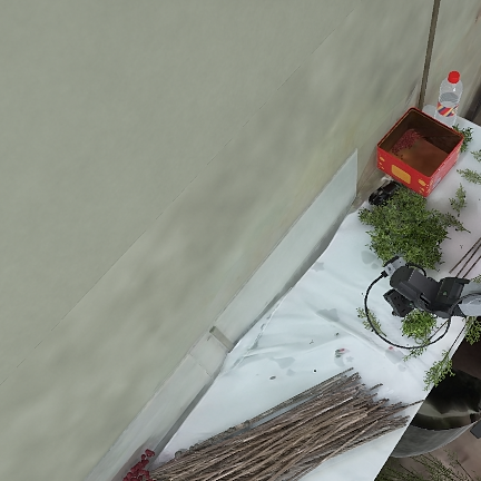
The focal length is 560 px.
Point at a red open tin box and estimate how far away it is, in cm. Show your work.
Position in the image: (420, 157)
Endpoints: (388, 131), (449, 170)
Span in pixels = sqrt((449 - 388)**2 + (170 - 131)**2) = 72 px
Physical span ~ 22.2 cm
Distance from the camera = focal length * physical span / span in pixels = 560 * 22.2 / 72 = 172.7 cm
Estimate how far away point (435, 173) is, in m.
1.59
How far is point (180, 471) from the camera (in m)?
1.36
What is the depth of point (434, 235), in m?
1.53
